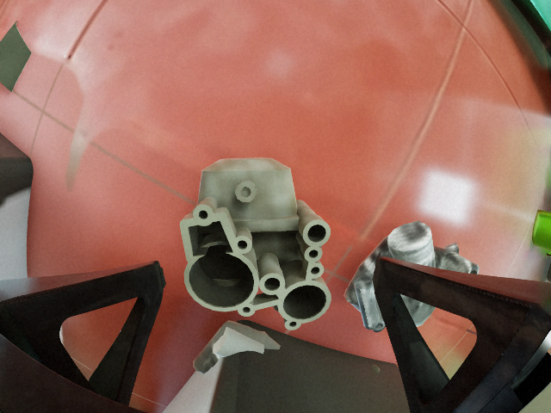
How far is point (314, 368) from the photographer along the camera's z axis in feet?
0.550

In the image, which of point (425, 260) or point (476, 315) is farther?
point (425, 260)

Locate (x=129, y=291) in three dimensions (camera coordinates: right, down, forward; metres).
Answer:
(-0.048, 0.028, 0.065)

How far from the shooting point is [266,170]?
0.115 m

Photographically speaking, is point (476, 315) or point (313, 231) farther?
point (313, 231)

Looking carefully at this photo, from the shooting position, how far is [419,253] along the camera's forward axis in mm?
124

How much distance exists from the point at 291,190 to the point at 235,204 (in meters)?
0.030

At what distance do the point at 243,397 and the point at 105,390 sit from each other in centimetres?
8.5

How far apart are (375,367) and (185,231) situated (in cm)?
25.5

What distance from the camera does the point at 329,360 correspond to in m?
0.191

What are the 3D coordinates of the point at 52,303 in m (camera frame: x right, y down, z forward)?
(-0.049, 0.021, 0.033)

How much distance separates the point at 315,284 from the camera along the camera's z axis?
0.364ft

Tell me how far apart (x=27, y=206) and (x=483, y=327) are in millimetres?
313

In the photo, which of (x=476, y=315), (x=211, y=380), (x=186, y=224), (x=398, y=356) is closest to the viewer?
(x=476, y=315)

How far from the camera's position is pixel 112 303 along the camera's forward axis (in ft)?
0.181

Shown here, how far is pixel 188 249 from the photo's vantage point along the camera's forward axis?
10.0cm

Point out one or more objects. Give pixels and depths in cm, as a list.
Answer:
- grey angular component (234, 335): 15.7 cm

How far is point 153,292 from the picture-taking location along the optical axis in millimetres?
81
